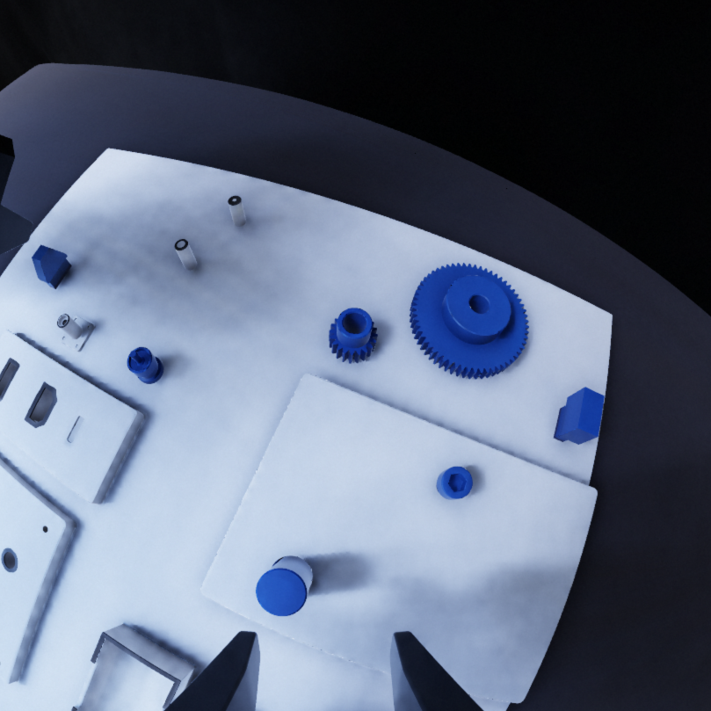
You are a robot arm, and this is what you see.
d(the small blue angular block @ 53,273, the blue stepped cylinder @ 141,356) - 3.7 in
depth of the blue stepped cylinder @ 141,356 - 6.8 in
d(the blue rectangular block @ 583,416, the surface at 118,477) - 8.5 in
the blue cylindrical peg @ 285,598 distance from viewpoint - 4.3 in
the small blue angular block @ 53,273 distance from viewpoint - 7.6 in
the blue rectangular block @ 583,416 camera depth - 6.4 in
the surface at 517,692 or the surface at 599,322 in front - The surface at 517,692
